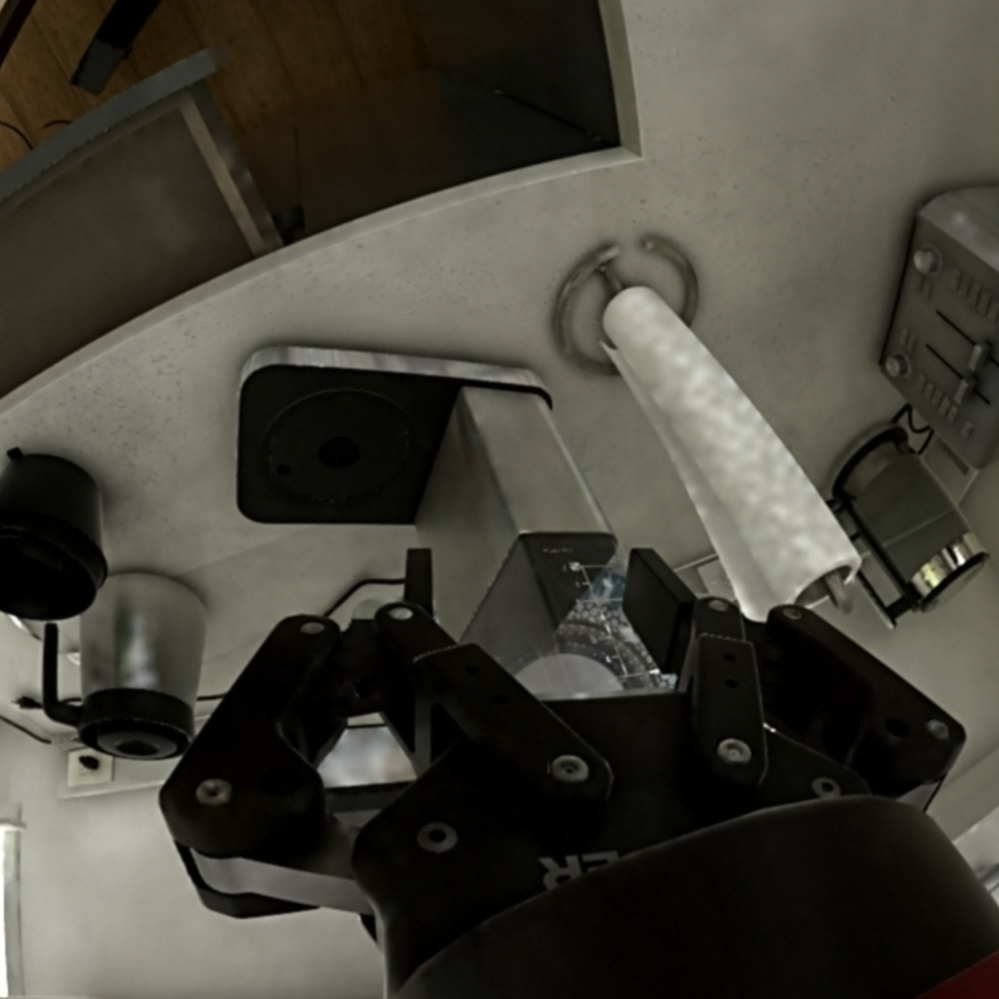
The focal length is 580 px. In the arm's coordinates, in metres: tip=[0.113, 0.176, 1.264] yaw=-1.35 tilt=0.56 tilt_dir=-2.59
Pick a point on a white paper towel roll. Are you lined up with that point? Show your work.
White paper towel roll: at (720, 446)
Where the gripper would land: (320, 83)
Error right in the image ≈ 0.183 m
Error up in the image ≈ -0.078 m
Image right, in the arm's axes = (cos(yaw), sin(yaw)) = (cos(-1.35), sin(-1.35)) = (0.219, -0.976)
Image up, in the arm's axes = (-sin(yaw), cos(yaw)) = (0.976, 0.219)
Move = error right × image right + error up × image up = 0.183 × (0.219, -0.976) + (-0.078) × (0.976, 0.219) = (-0.036, -0.196) m
New position = tip + move = (0.113, 0.176) + (-0.036, -0.196) = (0.077, -0.020) m
Distance to move = √((-0.036)² + (-0.196)²) = 0.199 m
Lined up (within 0.02 m)? 0.199 ≥ 0.02, so no
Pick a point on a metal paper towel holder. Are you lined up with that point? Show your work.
Metal paper towel holder: at (575, 279)
Where the gripper would land: (320, 83)
Error right in the image ≈ 0.151 m
Error up in the image ≈ -0.057 m
Image right, in the arm's axes = (cos(yaw), sin(yaw)) = (cos(-1.35), sin(-1.35)) = (0.219, -0.976)
Image up, in the arm's axes = (-sin(yaw), cos(yaw)) = (0.976, 0.219)
Move = error right × image right + error up × image up = 0.151 × (0.219, -0.976) + (-0.057) × (0.976, 0.219) = (-0.023, -0.160) m
New position = tip + move = (0.113, 0.176) + (-0.023, -0.160) = (0.090, 0.016) m
Distance to move = √((-0.023)² + (-0.160)²) = 0.162 m
Lined up (within 0.02 m)? 0.162 ≥ 0.02, so no
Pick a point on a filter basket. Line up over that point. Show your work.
Filter basket: at (62, 499)
Where the gripper would land: (320, 83)
Error right in the image ≈ -0.288 m
Error up in the image ≈ -0.171 m
Image right, in the arm's axes = (cos(yaw), sin(yaw)) = (cos(-1.35), sin(-1.35)) = (0.219, -0.976)
Image up, in the arm's axes = (-sin(yaw), cos(yaw)) = (0.976, 0.219)
Move = error right × image right + error up × image up = -0.288 × (0.219, -0.976) + (-0.171) × (0.976, 0.219) = (-0.230, 0.244) m
New position = tip + move = (0.113, 0.176) + (-0.230, 0.244) = (-0.117, 0.420) m
Distance to move = √((-0.230)² + 0.244²) = 0.335 m
Lined up before the move (within 0.02 m)? 0.335 ≥ 0.02, so no
